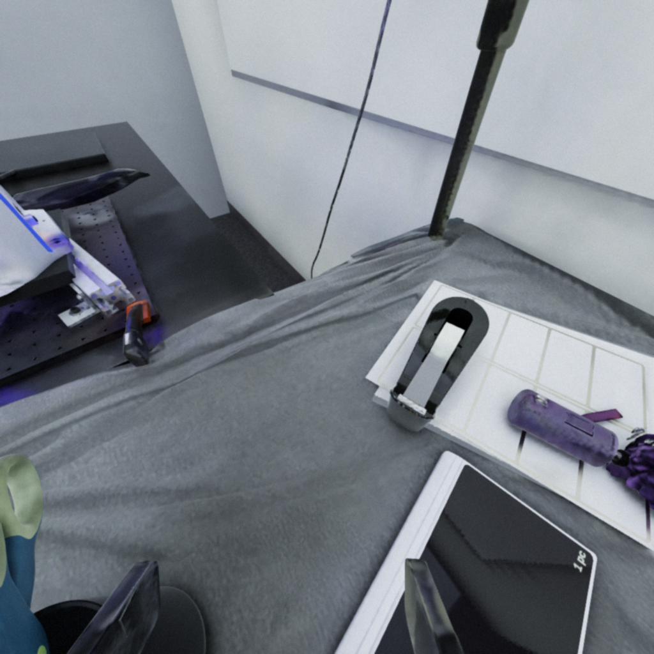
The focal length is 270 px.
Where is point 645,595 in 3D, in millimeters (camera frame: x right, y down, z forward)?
(240, 203, 202)

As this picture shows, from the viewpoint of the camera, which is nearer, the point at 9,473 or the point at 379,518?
the point at 9,473

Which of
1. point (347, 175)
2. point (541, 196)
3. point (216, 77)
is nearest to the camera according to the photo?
point (541, 196)

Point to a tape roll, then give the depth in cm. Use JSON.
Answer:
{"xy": [447, 342], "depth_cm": 26.8}

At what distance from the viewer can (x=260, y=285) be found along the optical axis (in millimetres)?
424

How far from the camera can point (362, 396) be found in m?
0.306

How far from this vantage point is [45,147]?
0.777 meters

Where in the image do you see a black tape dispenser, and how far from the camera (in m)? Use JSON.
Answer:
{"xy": [421, 380], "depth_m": 0.247}

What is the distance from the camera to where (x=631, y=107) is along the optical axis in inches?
12.48

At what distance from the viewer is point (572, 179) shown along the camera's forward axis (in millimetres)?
387

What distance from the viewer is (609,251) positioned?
1.280 ft

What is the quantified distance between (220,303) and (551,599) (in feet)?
1.457

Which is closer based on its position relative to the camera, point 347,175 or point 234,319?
point 234,319

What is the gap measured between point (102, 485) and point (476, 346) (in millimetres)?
386

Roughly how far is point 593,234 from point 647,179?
7.9 centimetres

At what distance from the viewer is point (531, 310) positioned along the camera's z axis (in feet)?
1.279

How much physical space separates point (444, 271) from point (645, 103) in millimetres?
275

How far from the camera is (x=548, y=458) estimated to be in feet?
0.850

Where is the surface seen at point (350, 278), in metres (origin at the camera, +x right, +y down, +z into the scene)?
(0.037, -0.076, 0.423)
